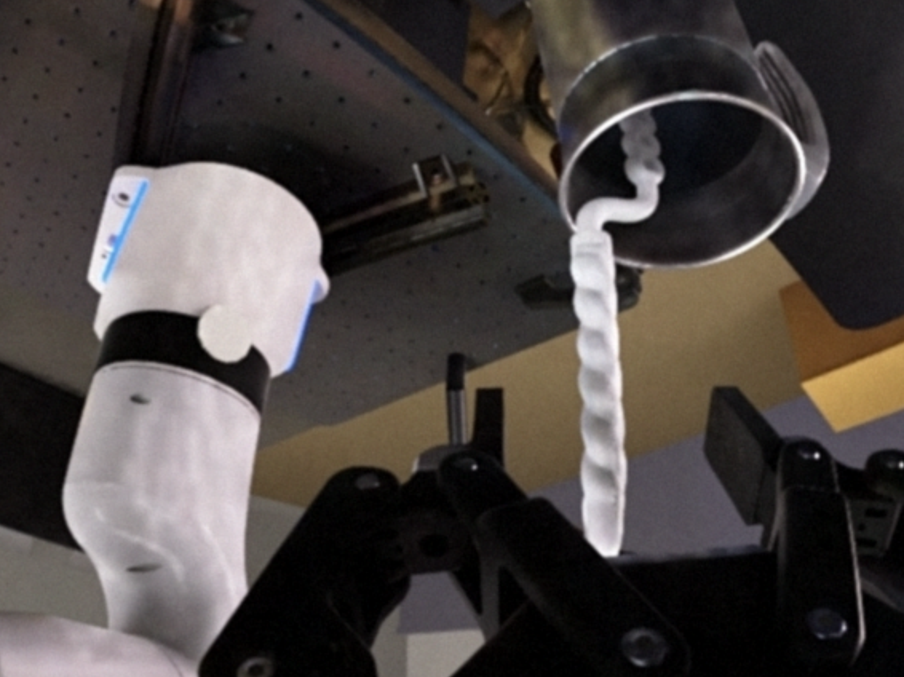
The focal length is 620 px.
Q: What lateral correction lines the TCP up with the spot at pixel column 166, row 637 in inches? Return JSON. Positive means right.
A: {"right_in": -8.3}
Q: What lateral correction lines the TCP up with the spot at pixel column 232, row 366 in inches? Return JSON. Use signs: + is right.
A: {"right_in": -7.0}
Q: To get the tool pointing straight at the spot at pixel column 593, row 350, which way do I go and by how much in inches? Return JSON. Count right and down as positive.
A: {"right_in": -0.1, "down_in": -0.5}
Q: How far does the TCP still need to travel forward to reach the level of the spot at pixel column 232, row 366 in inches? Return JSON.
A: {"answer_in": 6.1}
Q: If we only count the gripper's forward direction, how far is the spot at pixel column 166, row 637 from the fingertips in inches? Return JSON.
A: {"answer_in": 2.3}
